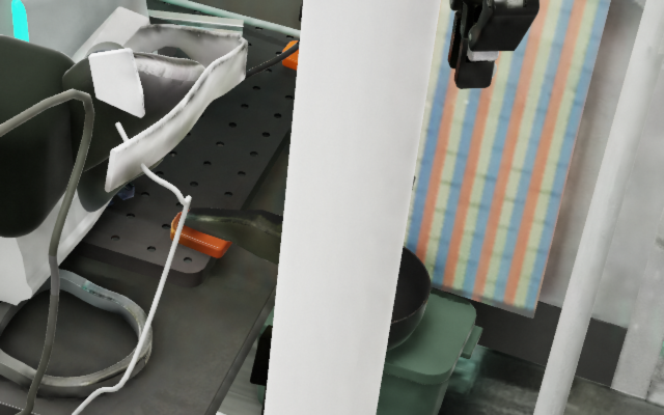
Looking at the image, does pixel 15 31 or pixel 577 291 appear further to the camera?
pixel 577 291

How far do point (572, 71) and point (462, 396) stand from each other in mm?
526

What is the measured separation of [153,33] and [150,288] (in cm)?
16.7

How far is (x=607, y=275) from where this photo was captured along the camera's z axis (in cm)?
239.9

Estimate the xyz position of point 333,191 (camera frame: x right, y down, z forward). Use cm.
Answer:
(0.0, -0.4, 46.0)

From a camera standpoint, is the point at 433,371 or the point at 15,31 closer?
the point at 15,31

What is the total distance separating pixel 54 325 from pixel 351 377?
0.504 m

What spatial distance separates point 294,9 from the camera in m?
1.469

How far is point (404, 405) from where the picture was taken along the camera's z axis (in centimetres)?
229.6

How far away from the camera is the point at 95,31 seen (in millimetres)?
1191

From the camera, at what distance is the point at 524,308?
2326 mm

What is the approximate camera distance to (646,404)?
2479mm

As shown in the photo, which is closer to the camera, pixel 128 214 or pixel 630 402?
pixel 128 214

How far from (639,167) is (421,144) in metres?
0.277

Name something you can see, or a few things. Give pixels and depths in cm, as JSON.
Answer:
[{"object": "grey ring", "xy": [131, 316], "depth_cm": 115.4}]

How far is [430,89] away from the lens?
2.210m

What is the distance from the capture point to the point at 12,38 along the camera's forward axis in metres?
1.076

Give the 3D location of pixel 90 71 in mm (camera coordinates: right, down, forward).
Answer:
(-137, -77, 1045)
